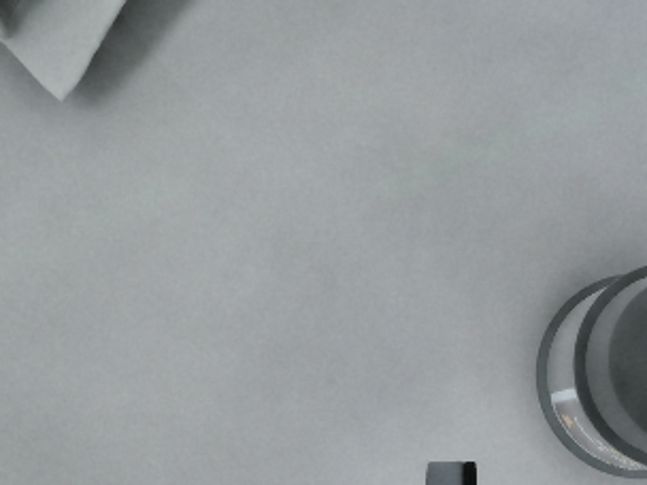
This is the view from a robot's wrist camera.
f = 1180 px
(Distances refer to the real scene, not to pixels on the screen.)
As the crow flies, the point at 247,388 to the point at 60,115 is 7.6 centimetres.
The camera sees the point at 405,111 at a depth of 26.8 centimetres.
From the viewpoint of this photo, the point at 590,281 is 25.8 centimetres away.
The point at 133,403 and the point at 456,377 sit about 7.2 centimetres from each other.
